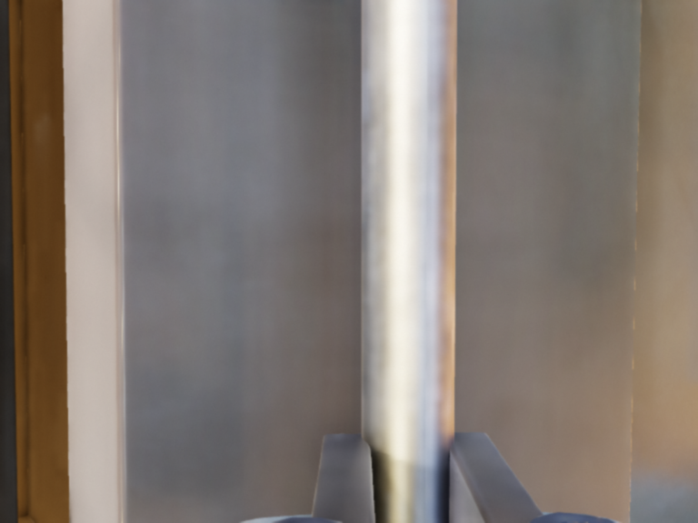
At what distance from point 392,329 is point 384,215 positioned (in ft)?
0.054

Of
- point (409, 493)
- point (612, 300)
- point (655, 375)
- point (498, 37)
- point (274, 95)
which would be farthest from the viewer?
point (655, 375)

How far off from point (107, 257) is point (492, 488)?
6.6 cm

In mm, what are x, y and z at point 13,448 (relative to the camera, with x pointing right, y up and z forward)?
(-83, -46, 166)

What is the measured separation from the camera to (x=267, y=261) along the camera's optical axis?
11.9 centimetres

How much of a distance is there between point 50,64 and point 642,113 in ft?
1.402

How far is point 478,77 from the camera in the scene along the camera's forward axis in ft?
0.513

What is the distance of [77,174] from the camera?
112 mm

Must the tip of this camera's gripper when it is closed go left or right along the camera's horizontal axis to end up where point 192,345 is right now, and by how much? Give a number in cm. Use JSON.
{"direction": "left", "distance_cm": 3.5}

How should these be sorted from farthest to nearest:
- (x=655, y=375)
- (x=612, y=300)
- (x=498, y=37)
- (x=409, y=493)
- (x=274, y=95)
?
(x=655, y=375), (x=612, y=300), (x=498, y=37), (x=274, y=95), (x=409, y=493)

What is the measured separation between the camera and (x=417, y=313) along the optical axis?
0.315ft

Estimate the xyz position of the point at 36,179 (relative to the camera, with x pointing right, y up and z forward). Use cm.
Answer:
(-25.7, 6.8, 55.0)

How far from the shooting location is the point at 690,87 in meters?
0.387

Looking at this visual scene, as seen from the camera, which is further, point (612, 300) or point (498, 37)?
point (612, 300)

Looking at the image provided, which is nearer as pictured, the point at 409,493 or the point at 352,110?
the point at 409,493

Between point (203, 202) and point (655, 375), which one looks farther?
point (655, 375)

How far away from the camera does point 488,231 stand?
6.34 inches

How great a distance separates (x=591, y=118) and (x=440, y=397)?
12.5cm

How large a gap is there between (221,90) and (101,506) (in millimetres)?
71

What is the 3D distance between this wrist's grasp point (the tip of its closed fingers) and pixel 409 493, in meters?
0.012

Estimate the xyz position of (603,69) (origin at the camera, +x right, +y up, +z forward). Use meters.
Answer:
(0.074, 0.056, 0.195)

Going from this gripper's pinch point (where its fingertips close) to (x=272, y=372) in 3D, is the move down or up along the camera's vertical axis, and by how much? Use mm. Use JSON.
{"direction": "up", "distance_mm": 18}

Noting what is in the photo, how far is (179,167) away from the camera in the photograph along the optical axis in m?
0.107

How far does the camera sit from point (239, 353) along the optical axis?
116 millimetres

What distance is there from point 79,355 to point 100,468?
19 millimetres

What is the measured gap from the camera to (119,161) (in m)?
0.101

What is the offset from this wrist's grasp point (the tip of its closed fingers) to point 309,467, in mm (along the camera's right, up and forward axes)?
(-16, -1, 18)
